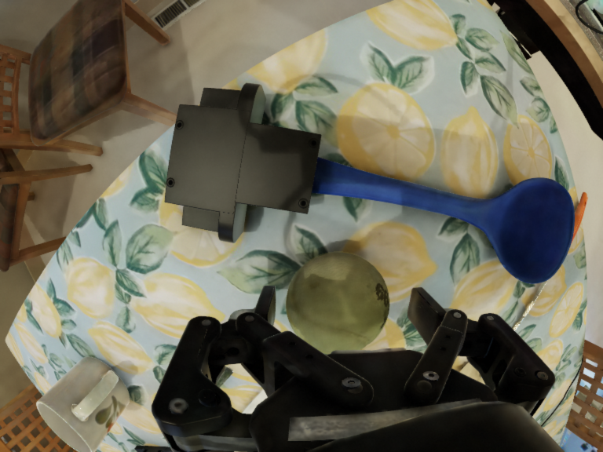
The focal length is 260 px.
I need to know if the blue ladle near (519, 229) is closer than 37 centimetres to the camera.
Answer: Yes
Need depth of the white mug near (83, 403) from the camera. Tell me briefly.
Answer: Roughly 14.4 centimetres from the viewpoint.
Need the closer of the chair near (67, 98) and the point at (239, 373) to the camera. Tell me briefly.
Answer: The point at (239, 373) sits closer.
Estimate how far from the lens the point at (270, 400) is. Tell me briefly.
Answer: About 6.7 centimetres from the camera.
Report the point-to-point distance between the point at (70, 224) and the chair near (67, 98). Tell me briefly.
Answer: Estimated: 82.7 centimetres.
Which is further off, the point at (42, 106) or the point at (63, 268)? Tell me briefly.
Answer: The point at (42, 106) is farther.
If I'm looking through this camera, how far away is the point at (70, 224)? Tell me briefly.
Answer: 97.4 centimetres from the camera.
